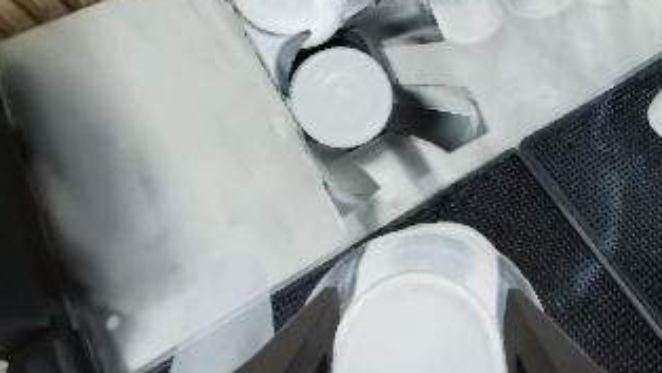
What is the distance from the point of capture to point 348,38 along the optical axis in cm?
47.1

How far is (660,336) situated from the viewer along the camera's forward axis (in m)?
0.367

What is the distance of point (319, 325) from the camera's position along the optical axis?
9.3 cm

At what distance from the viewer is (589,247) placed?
16.04 inches

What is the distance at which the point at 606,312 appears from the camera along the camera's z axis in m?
0.389

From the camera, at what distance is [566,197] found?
42.8 cm

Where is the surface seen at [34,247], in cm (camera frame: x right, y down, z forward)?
(-25.6, 5.3, 49.9)

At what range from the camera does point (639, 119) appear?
43.7cm

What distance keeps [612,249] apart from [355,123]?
29.4cm

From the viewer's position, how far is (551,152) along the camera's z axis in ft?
1.467

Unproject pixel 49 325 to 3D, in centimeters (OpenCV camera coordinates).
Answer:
(-22.2, 11.5, 45.8)

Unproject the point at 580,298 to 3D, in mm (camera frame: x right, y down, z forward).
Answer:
(254, 111, 400)

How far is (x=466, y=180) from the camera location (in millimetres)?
457
